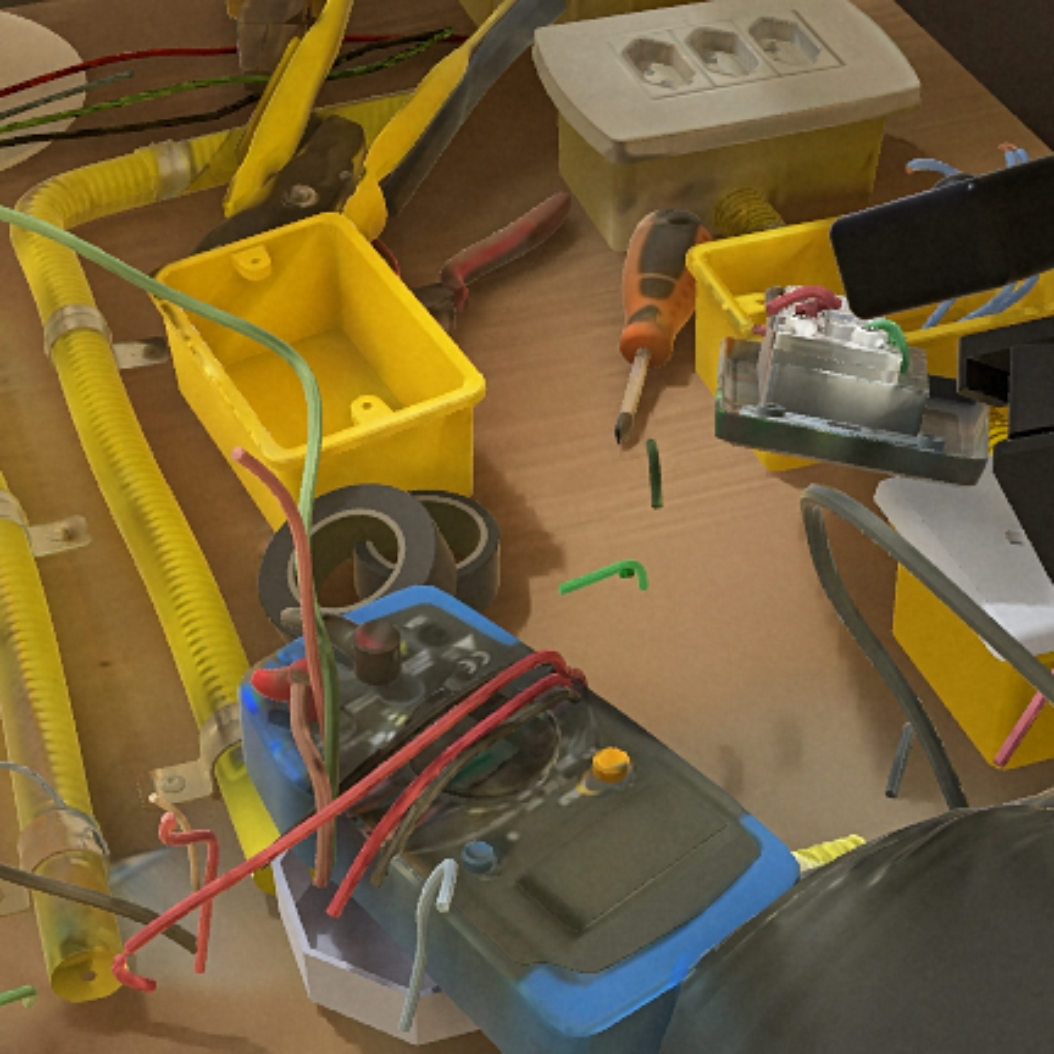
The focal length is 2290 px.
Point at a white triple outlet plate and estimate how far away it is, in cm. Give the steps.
Pixel: (638, 84)
Opposite edges: (553, 100), (897, 47)
Apparent size = √((897 − 553)² + (100 − 47)²) = 348 px
Physical size ≈ 12.2 cm
Distance from the camera = focal length × physical size ÷ apparent size = 2290 × 12.2 ÷ 348 = 80.3 cm
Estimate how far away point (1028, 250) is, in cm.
46.5
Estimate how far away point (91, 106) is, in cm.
86.1
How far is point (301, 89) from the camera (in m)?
0.828
